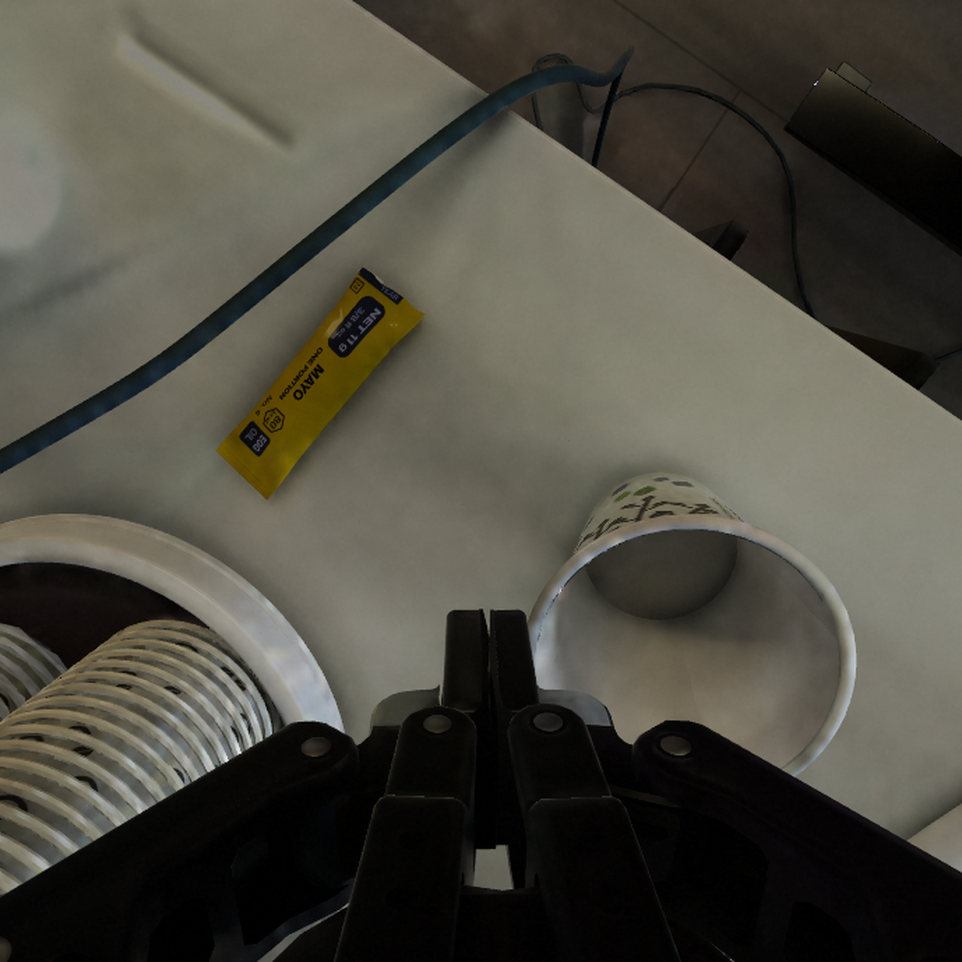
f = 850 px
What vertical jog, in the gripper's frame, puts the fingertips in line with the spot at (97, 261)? up by 5.9 centimeters
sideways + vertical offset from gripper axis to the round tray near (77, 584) left by 16.8 centimeters, down by 6.7 centimeters
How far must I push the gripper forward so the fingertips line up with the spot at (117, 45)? 20.6 centimeters
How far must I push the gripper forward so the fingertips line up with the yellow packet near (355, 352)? 17.6 centimeters
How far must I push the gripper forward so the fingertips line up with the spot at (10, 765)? 5.5 centimeters
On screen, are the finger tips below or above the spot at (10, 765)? above
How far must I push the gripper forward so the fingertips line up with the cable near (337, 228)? 13.1 centimeters
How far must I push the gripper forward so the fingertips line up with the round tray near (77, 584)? 16.9 centimeters
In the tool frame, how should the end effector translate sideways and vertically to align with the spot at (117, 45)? left by 13.1 centimeters, up by 13.4 centimeters
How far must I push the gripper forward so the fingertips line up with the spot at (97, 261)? 20.3 centimeters
